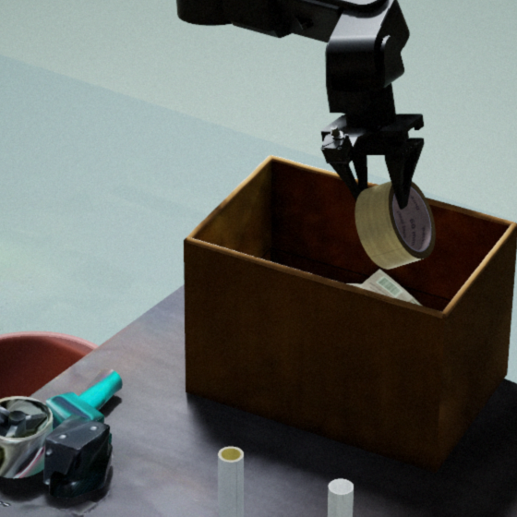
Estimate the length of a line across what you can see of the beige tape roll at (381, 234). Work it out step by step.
Actual size ~ 9.5 cm
Edges: (383, 183), (407, 263)
Apparent size = sqrt((407 - 383)**2 + (263 - 183)**2) = 84 px
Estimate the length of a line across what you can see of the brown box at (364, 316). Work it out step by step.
Actual size ~ 42.6 cm
Edges: (183, 266), (508, 356)
Apparent size = sqrt((508 - 183)**2 + (356 - 266)**2) = 337 px
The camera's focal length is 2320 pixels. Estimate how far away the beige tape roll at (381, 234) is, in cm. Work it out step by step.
Depth = focal length * actual size / apparent size = 2320 * 9.5 / 84 = 262.4 cm
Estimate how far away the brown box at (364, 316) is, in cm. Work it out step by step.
Depth = focal length * actual size / apparent size = 2320 * 42.6 / 337 = 293.3 cm
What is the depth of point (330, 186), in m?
2.933
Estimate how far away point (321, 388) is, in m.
2.797
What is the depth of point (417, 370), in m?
2.713
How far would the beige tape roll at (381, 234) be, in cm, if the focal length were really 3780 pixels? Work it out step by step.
Depth = focal length * actual size / apparent size = 3780 * 9.5 / 84 = 427.5 cm
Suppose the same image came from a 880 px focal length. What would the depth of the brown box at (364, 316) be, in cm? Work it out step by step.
Depth = focal length * actual size / apparent size = 880 * 42.6 / 337 = 111.2 cm
